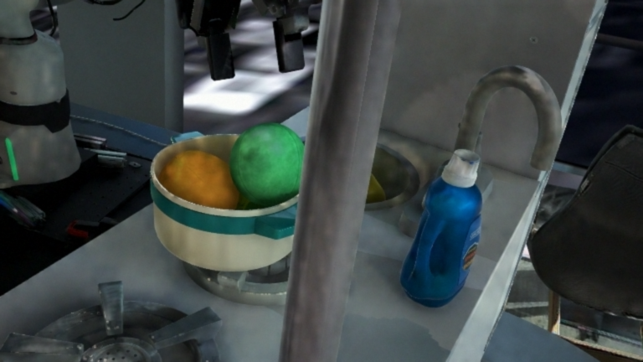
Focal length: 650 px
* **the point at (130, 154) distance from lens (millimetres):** 1277
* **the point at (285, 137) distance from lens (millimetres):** 489
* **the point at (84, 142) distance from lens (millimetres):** 1276
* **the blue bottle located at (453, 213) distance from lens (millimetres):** 479
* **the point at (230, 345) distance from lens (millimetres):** 463
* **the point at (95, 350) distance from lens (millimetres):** 428
